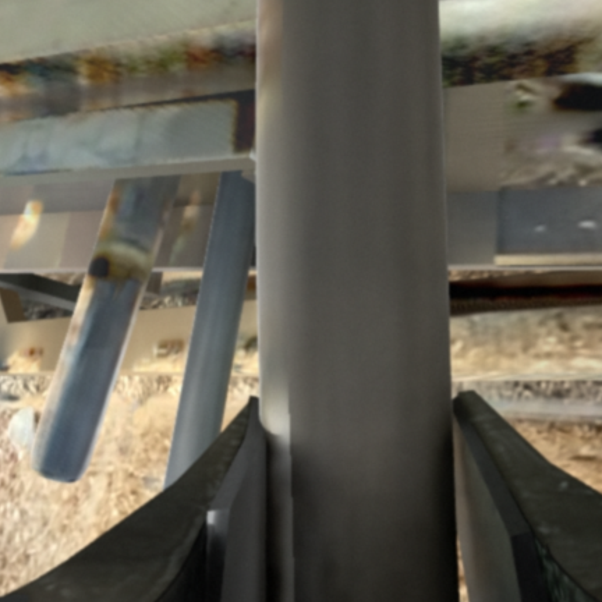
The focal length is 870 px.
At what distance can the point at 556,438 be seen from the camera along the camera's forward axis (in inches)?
38.86

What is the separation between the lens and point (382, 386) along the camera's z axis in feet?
0.40

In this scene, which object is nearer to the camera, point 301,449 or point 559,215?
point 301,449

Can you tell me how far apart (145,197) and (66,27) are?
0.580ft

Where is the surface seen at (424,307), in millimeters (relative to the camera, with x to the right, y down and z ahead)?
(18, 1, 128)

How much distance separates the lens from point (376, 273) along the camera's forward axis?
0.13 m

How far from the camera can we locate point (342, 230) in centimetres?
12.9

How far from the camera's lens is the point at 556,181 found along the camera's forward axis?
449mm

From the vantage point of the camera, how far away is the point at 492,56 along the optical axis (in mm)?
314

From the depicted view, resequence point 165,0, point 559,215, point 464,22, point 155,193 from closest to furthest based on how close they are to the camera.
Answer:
point 464,22 → point 165,0 → point 559,215 → point 155,193

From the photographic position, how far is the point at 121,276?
519 millimetres

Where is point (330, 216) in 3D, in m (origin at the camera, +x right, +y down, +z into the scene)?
(0.004, -0.012, 0.129)

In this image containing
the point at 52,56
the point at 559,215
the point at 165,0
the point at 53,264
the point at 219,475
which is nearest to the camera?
the point at 219,475

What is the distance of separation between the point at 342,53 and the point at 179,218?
17.13 inches

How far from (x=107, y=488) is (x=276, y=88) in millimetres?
1379

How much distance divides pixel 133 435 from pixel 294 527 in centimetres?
137.2

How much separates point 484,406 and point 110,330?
1.338 feet

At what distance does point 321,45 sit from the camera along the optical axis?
137mm

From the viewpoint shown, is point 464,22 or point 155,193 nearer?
point 464,22

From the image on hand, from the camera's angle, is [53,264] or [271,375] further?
[53,264]

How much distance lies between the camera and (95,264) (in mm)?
525

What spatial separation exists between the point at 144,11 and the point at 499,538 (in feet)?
0.95

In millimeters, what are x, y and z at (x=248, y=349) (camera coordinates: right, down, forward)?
(-48, 44, 806)
